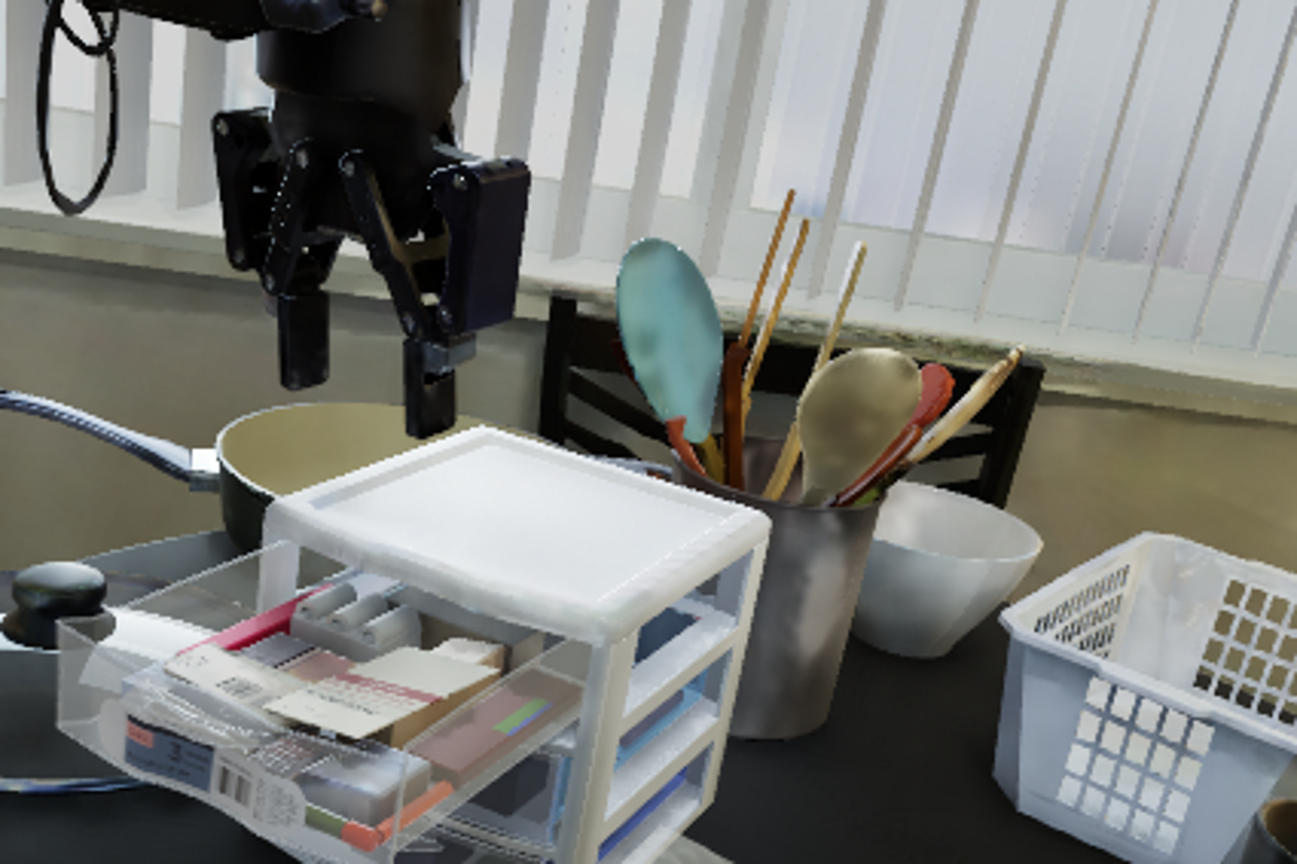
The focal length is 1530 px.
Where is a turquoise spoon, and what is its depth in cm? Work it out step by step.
Location: (663, 315)
Edges: (641, 240), (706, 436)
Span in the image = √((706 - 641)² + (436 - 240)²) = 206 px
True span ≈ 12.1 cm
Depth = focal length × true span / span in the image = 1530 × 12.1 / 206 = 89.9 cm
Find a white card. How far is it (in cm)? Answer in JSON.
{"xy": [373, 685], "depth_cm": 61.1}
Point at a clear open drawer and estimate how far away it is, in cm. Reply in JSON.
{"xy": [270, 767], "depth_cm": 54.0}
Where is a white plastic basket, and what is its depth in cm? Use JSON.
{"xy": [1124, 786], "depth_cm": 93.0}
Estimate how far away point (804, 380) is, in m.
1.464
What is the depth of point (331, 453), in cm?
119.8
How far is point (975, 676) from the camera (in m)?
1.062
